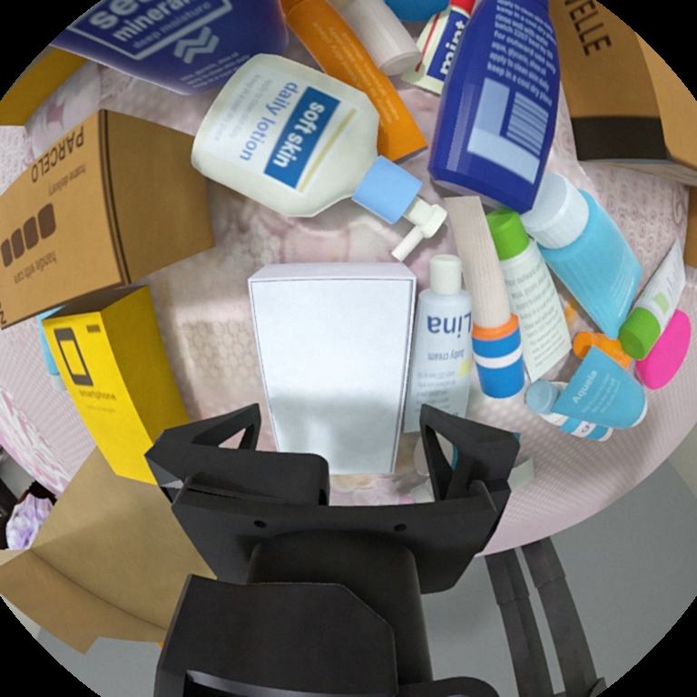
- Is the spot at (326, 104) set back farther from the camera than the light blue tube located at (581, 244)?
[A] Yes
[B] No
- B
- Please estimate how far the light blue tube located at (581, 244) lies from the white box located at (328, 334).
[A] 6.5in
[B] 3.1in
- A
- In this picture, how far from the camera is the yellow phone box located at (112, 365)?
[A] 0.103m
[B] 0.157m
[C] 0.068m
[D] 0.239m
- B
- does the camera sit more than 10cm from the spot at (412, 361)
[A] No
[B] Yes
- B
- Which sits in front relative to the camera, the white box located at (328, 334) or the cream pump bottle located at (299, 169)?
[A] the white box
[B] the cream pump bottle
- B
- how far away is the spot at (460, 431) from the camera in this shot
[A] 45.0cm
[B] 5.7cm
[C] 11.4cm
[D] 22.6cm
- C
